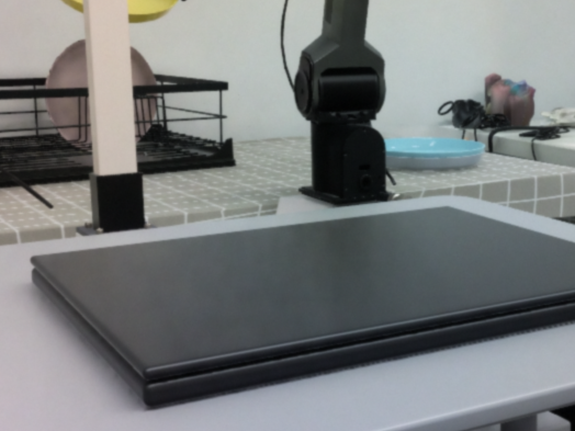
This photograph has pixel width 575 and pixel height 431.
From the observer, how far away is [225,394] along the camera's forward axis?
1.433ft

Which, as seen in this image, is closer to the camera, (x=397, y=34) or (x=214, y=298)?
(x=214, y=298)

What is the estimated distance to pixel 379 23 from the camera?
1904 millimetres

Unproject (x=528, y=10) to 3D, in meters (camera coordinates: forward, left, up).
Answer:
(2.065, -0.517, 0.441)

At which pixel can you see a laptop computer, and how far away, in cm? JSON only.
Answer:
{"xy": [315, 276], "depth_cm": 55.5}

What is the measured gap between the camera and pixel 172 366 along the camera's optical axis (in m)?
0.42

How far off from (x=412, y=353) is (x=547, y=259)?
149 millimetres

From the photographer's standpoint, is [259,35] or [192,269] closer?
[192,269]

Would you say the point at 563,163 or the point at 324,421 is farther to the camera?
the point at 563,163

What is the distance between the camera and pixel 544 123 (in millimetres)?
1949

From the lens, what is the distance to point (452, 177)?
1.37 m

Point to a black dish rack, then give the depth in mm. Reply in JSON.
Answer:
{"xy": [35, 92], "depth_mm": 1322}

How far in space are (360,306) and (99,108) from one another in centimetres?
53.3

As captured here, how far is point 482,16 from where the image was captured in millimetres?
2013

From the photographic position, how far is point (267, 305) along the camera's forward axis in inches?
19.77

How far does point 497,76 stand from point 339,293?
155.2cm

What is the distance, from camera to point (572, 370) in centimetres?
45.5

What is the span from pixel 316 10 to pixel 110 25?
0.94 metres

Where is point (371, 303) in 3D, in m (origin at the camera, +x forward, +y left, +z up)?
(0.502, -0.044, -0.046)

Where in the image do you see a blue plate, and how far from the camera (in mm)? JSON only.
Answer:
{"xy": [442, 147], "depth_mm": 1561}
